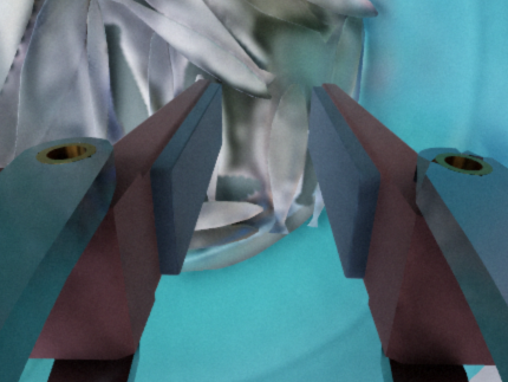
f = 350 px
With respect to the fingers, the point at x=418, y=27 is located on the right.
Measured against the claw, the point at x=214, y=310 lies left.
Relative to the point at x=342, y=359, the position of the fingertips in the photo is higher.
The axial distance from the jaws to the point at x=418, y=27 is 39 millimetres.
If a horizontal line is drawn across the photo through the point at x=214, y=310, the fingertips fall above it.
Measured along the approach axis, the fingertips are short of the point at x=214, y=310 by 42 millimetres.
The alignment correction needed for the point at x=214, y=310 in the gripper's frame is 29 millimetres left and 123 millimetres down.
